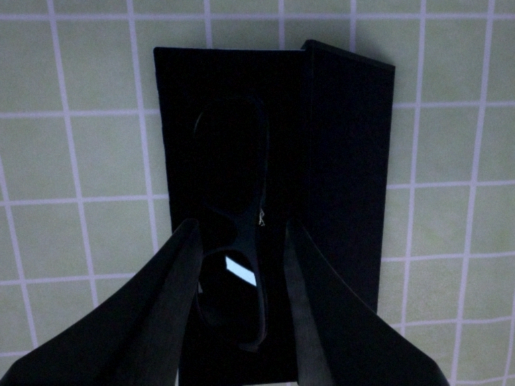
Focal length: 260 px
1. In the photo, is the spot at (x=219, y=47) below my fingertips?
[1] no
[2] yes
1
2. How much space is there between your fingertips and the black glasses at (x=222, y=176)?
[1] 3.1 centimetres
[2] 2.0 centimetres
1
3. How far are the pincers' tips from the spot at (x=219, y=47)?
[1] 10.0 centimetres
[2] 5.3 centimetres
1
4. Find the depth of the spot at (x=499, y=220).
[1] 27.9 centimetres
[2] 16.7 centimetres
2
